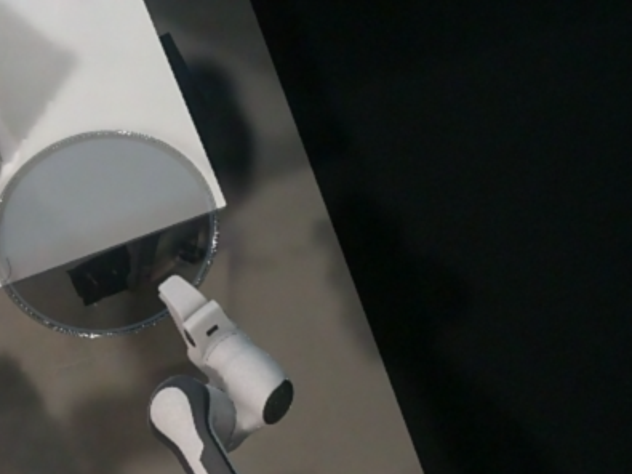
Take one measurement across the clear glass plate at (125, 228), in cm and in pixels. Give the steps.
True size ≈ 37.7 cm
Edges: (24, 313), (183, 153)
Size in the image = sqrt((183 - 24)^2 + (313 - 153)^2) = 226 px
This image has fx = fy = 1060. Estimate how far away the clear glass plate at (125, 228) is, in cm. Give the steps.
Distance from the camera = focal length * true size / size in the image = 1060 * 37.7 / 226 = 176.8 cm
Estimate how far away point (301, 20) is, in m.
2.78
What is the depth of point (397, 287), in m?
2.69
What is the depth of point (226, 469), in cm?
147.7
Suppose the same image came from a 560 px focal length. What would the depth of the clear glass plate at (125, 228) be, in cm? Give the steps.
Distance from the camera = focal length * true size / size in the image = 560 * 37.7 / 226 = 93.4 cm
